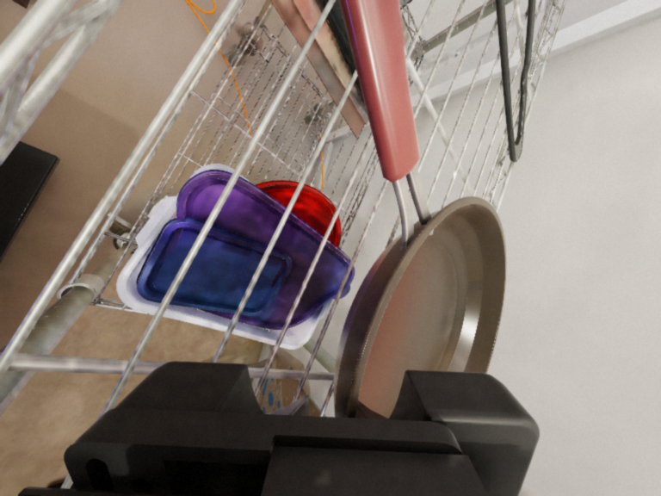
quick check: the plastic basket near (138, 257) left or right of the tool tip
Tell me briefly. Confirmed: left.
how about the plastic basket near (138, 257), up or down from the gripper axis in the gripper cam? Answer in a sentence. It has to go up to point at the plastic basket near (138, 257).
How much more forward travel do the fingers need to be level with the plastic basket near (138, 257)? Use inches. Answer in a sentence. That'd be 4.0 inches.
